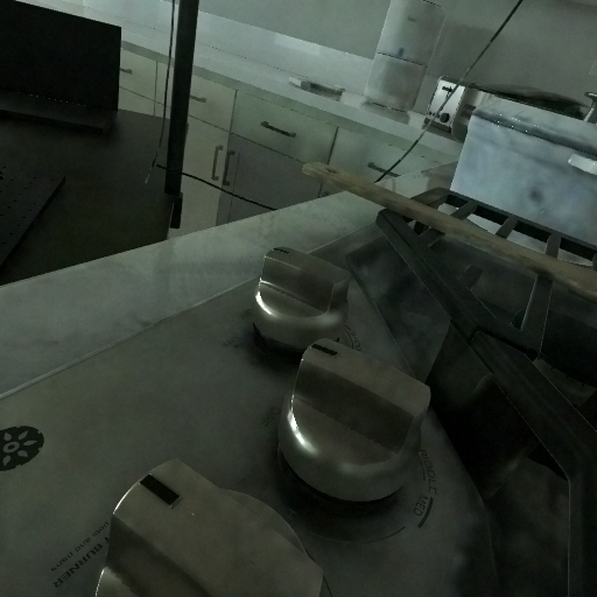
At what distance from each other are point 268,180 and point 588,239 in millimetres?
1372

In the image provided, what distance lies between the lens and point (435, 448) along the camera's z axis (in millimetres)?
149

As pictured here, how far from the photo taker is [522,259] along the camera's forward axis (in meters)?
0.247

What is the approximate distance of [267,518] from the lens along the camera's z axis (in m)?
0.091

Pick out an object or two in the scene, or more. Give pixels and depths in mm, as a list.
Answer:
- wooden spatula (357, 187): 290 mm
- hob grate (456, 388): 176 mm
- stove knob (391, 404): 109 mm

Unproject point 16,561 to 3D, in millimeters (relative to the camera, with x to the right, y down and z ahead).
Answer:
(-65, 61, 96)

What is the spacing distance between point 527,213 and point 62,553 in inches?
18.13

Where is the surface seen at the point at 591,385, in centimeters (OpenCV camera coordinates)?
(15.7, 4.6, 22.2)

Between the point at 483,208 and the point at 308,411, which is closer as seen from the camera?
the point at 308,411

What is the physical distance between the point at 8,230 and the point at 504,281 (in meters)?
0.565

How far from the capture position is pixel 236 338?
0.187 metres

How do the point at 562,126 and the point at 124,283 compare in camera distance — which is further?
the point at 562,126

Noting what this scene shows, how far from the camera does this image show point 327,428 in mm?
117

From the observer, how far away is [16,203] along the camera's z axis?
22.79 inches

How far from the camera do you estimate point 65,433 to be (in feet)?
0.420

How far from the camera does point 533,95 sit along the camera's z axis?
3.465 ft

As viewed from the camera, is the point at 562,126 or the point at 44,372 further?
the point at 562,126

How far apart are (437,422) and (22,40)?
1.367m
